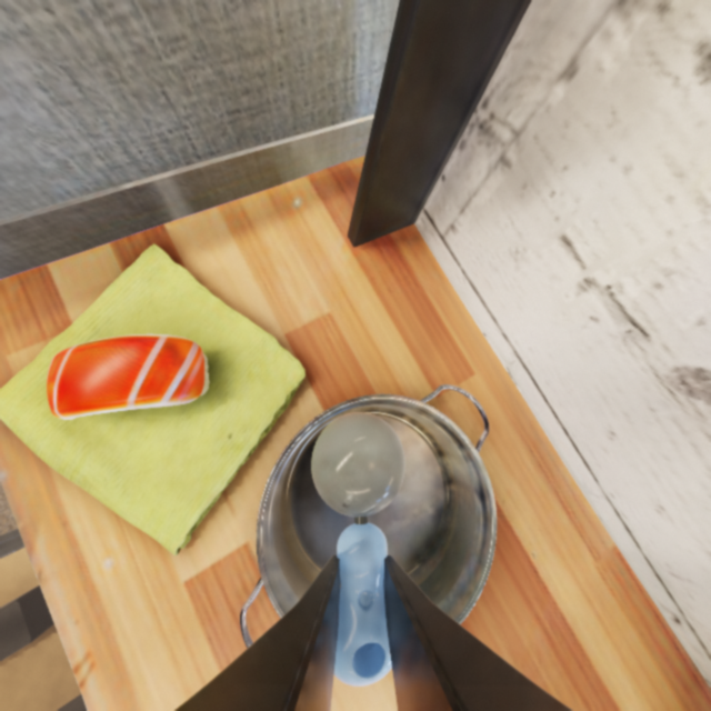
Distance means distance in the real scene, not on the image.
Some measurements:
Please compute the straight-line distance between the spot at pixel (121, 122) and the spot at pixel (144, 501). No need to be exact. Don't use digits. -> Eighteen centimetres
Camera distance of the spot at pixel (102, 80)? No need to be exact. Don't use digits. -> Eleven centimetres
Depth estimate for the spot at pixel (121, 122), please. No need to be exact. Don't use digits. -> Twelve centimetres
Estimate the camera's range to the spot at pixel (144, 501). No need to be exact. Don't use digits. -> Eleven centimetres
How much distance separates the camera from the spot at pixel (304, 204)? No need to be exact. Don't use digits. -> Sixteen centimetres
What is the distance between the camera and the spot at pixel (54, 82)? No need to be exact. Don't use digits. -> Eleven centimetres
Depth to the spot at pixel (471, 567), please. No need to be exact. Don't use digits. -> Eleven centimetres
